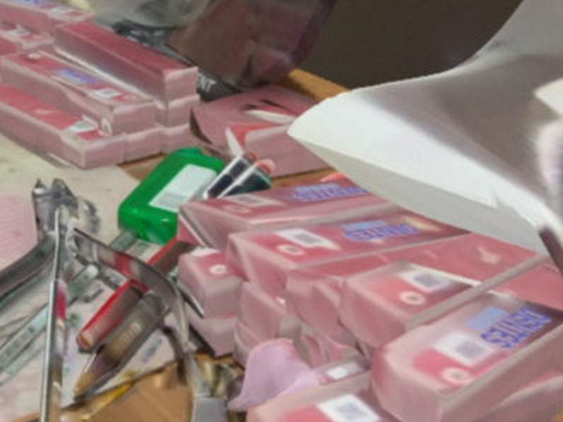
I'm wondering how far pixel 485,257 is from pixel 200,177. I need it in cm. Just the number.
17.2

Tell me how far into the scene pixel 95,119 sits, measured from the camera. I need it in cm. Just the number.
46.2

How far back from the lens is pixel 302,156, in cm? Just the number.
47.0

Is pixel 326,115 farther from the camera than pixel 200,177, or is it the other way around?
pixel 200,177

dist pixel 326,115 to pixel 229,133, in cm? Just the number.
18.2

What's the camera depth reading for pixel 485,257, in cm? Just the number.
28.7

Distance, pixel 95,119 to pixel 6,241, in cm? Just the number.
10.0

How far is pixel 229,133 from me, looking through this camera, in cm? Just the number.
44.9

